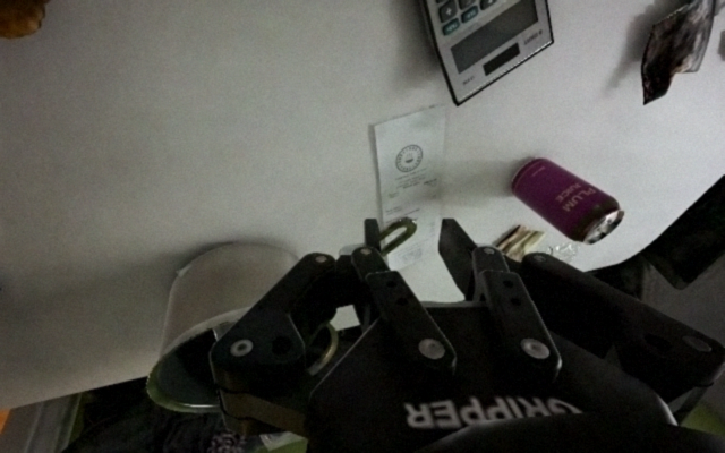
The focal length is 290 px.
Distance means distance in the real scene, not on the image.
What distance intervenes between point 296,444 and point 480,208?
86.0cm

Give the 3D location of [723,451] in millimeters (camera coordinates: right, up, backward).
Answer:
(44, -27, -36)

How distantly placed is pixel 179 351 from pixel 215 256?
4.63 inches

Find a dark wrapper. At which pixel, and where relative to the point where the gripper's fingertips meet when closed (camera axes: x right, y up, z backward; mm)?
(676, 40), offset (338, 219, -171)

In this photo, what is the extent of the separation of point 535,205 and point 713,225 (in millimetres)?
1309

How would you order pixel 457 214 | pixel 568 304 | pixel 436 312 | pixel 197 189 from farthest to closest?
1. pixel 457 214
2. pixel 197 189
3. pixel 568 304
4. pixel 436 312

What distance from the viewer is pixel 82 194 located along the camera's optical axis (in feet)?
0.766

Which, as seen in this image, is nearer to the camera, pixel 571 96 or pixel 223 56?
pixel 223 56

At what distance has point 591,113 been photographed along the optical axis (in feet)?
1.307

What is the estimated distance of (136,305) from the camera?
32.2cm

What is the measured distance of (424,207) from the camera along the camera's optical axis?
0.392 m

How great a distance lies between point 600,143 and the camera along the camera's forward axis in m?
0.450

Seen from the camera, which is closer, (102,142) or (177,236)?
(102,142)

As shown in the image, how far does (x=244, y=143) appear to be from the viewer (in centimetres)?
25.4

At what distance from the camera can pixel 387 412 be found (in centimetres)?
6.2

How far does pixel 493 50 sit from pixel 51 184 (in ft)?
1.224

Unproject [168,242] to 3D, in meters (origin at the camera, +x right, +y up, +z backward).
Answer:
(-0.190, -0.016, -0.288)

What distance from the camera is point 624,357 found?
0.082 metres

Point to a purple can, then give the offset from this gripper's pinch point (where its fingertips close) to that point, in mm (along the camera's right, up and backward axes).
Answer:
(602, 214), offset (245, 17, -163)
